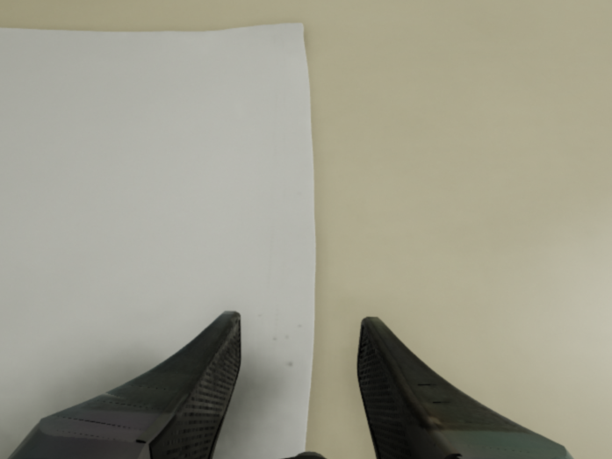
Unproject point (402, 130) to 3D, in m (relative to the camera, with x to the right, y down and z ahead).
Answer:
(0.066, -0.068, 0.226)

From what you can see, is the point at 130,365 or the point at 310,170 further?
the point at 310,170

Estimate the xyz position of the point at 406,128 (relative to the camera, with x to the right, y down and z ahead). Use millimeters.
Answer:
(69, -70, 227)

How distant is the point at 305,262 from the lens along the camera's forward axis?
0.174 m

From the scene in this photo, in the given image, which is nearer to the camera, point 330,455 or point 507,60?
point 330,455

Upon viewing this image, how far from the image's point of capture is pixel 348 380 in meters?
0.152

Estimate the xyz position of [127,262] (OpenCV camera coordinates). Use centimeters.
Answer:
(-9.5, 1.8, 17.2)

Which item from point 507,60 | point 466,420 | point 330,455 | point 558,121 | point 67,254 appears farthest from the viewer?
point 507,60

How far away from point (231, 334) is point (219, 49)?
237 millimetres

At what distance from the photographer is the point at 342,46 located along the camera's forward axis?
268 millimetres

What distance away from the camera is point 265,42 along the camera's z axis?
0.854ft

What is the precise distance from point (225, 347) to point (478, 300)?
133 millimetres

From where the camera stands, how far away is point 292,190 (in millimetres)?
197

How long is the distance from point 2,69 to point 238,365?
295 millimetres

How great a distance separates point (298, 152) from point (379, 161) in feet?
0.172

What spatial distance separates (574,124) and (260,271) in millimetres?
239

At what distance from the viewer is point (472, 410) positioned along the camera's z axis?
0.228 ft

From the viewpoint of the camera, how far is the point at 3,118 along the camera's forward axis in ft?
0.710

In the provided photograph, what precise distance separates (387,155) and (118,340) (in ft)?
0.606

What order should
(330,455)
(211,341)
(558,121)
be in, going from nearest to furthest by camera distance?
(211,341) < (330,455) < (558,121)

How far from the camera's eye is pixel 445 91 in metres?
0.245

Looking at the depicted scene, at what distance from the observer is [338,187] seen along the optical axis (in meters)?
0.202

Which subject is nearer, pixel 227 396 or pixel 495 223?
pixel 227 396
